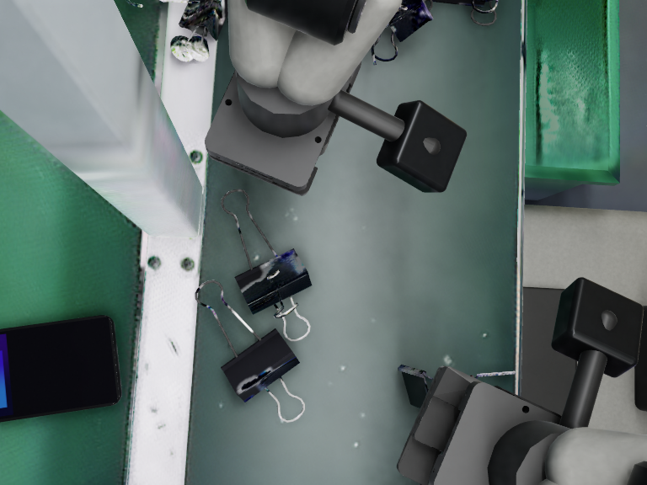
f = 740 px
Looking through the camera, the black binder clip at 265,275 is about 568 millimeters away.
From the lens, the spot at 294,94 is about 381 millimeters away.
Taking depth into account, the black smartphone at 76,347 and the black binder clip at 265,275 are 152 millimeters apart.
